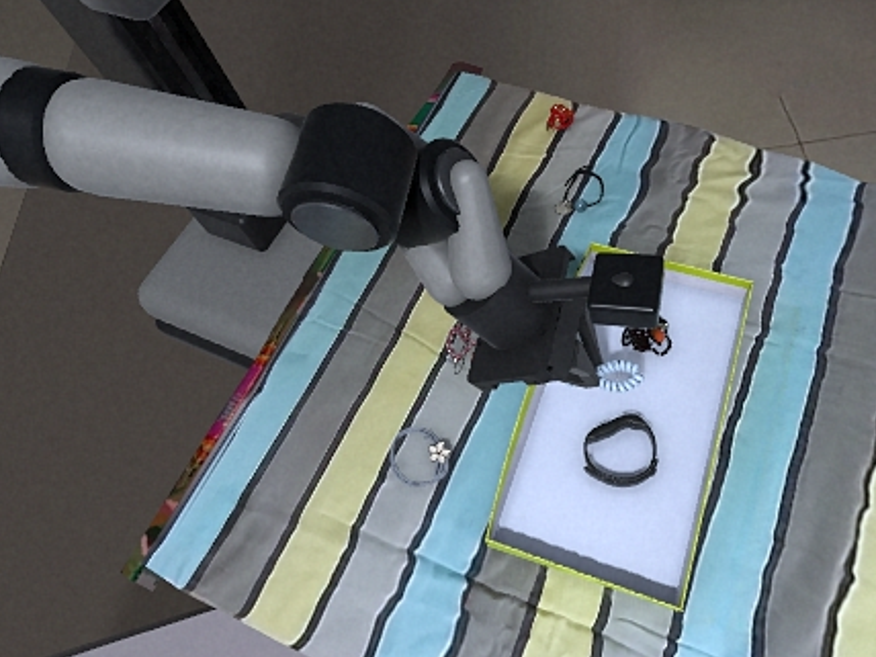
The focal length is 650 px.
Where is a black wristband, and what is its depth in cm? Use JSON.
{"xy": [600, 432], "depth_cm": 53.6}
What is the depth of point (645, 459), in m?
0.540
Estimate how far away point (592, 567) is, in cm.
50.5
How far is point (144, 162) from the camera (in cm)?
32.9
